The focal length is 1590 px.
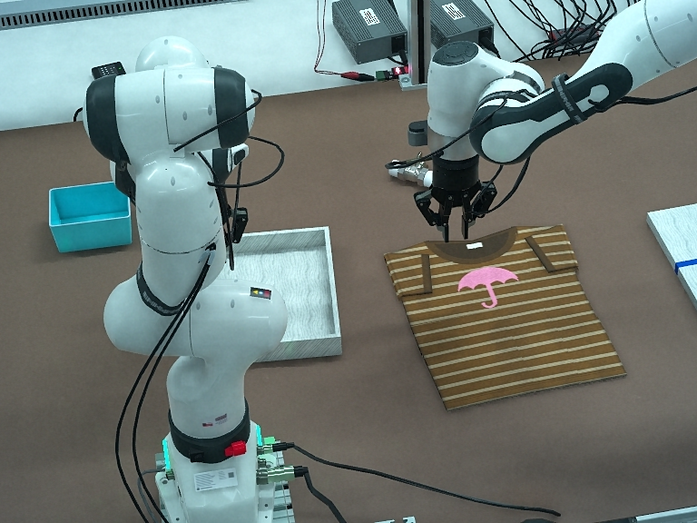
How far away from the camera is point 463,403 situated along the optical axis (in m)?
2.595

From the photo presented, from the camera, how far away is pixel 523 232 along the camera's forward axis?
9.521 feet

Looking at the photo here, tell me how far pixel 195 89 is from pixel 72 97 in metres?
1.332

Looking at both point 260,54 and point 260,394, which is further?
point 260,54

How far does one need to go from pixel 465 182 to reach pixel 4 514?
2.905ft

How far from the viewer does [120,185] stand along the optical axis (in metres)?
2.429

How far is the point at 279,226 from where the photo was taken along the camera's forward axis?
2953 millimetres

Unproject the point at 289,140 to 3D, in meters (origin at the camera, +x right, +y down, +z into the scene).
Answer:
(-0.117, -0.239, 3.146)

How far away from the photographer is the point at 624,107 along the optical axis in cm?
317.9

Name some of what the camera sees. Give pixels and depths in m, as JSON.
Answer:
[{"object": "blue box", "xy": [102, 202], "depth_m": 2.981}]

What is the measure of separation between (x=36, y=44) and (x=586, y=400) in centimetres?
152.5

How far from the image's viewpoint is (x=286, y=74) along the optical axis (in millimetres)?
3327

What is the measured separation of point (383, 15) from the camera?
132.68 inches

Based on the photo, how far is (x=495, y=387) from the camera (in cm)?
261.9

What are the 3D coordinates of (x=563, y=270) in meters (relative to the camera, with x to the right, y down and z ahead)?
(0.381, 0.015, 2.823)

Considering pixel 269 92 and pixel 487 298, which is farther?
pixel 269 92

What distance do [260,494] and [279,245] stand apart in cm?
60.3

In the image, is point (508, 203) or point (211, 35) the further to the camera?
point (211, 35)
